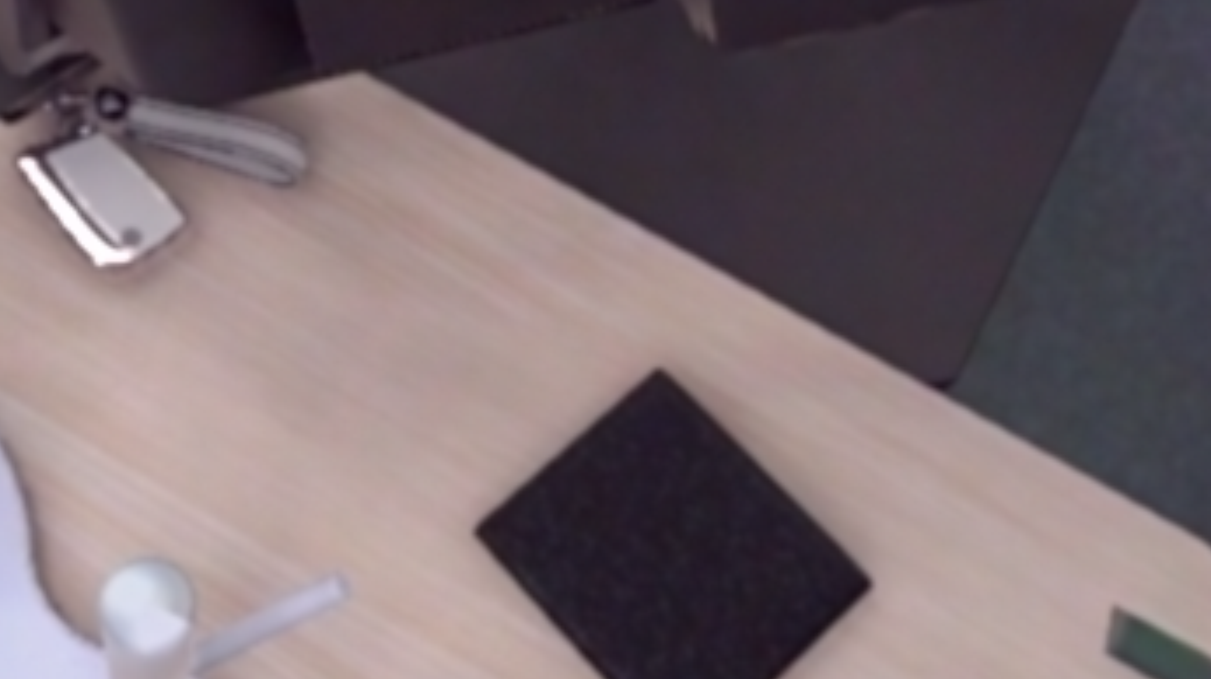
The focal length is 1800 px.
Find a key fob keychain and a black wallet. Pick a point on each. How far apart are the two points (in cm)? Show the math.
Key fob keychain: pixel (127, 239), depth: about 67.9 cm
Black wallet: pixel (670, 502), depth: about 65.8 cm
Gap across the image: about 22.3 cm
Depth gap = 67.9 - 65.8 = 2.1 cm
Distance = sqrt(gap across the image^2 + depth gap^2) = sqrt(22.3^2 + 2.1^2) = 22.4 cm
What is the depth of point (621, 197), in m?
1.101
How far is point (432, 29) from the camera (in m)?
0.498
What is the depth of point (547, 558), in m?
0.647
